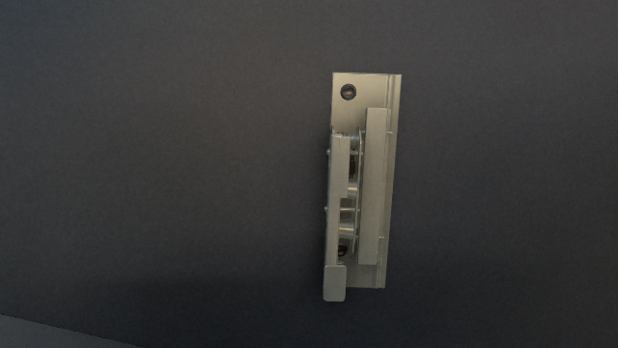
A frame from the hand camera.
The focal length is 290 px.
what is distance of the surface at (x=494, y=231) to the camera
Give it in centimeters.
13.7 cm
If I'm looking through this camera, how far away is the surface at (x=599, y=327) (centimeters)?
14.6 cm
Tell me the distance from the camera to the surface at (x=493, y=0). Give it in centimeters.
12.1 cm
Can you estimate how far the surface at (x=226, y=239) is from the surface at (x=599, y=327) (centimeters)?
19.2 cm
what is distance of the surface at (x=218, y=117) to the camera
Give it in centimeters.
12.5 cm
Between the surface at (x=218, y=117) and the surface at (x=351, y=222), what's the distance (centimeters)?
7.5 cm
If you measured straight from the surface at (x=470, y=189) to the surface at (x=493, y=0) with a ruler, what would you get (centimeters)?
8.2 cm
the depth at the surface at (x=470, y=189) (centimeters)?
13.4 cm
